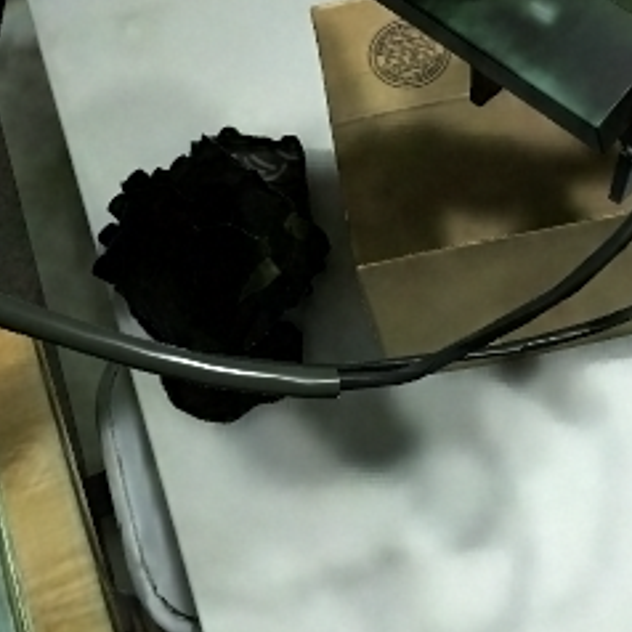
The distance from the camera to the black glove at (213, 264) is 71 centimeters.
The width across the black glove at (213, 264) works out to 9 centimeters.
